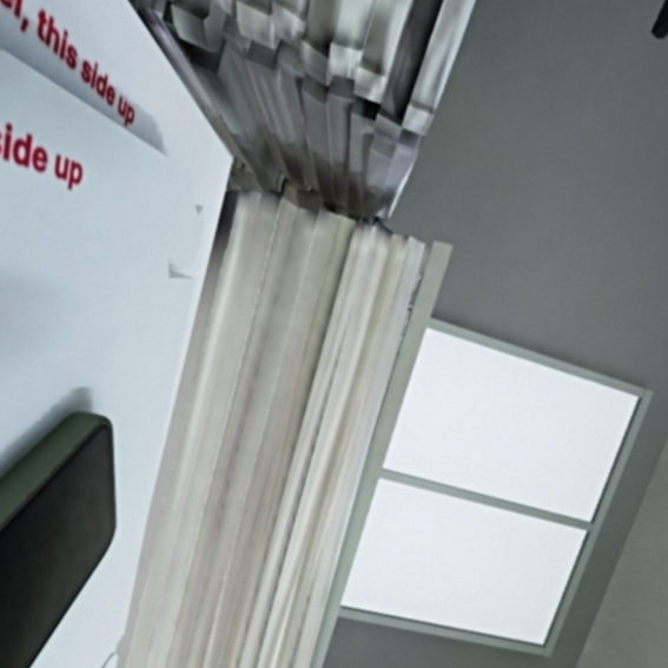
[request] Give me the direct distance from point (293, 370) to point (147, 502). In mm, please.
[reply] 173 mm
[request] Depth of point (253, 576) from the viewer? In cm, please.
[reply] 42 cm
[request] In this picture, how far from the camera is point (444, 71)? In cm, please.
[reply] 30 cm
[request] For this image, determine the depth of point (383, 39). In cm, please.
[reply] 29 cm
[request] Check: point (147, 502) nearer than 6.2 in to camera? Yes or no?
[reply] No
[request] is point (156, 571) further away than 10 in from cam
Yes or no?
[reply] Yes
